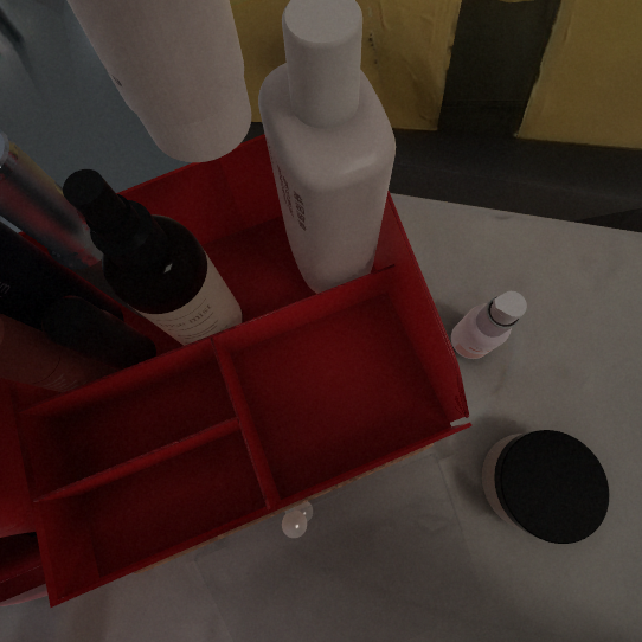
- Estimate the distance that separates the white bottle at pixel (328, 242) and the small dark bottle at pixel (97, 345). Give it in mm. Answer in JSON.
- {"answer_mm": 125}
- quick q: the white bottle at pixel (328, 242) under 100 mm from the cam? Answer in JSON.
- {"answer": false}
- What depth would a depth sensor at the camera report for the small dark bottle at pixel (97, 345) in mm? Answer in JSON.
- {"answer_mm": 222}
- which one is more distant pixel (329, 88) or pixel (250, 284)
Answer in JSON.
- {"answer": "pixel (250, 284)"}
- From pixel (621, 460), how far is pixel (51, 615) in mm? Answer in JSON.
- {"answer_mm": 494}
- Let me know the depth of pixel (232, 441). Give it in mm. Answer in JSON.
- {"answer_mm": 266}
